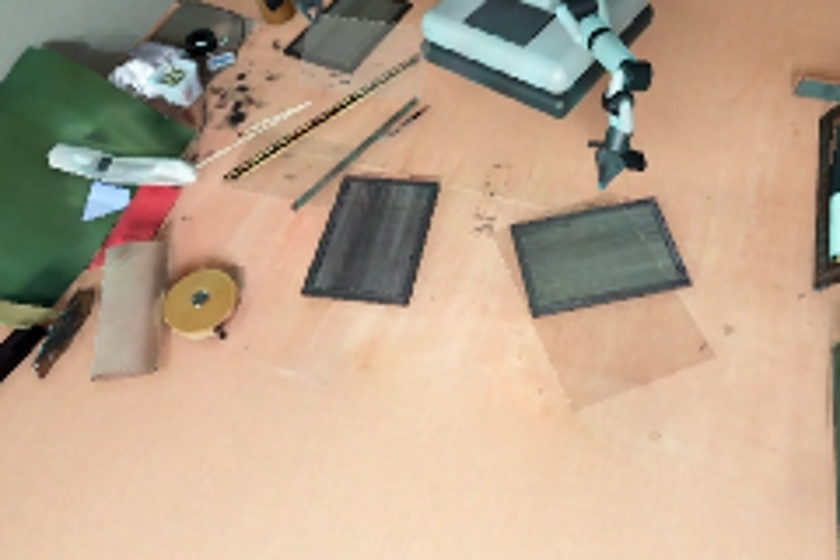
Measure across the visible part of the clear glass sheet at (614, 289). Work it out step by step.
Actual size ~ 31.0 cm
Edges: (536, 326), (661, 268)
Apparent size = sqrt((661 - 536)**2 + (326 - 268)**2) = 138 px
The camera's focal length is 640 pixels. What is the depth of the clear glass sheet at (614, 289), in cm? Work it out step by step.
Depth = focal length * actual size / apparent size = 640 * 31.0 / 138 = 143.8 cm
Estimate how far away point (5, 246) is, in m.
1.516
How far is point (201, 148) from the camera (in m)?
1.780
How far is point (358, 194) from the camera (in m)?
1.618
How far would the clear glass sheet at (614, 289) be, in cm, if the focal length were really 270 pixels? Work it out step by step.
Depth = focal length * actual size / apparent size = 270 * 31.0 / 138 = 60.7 cm
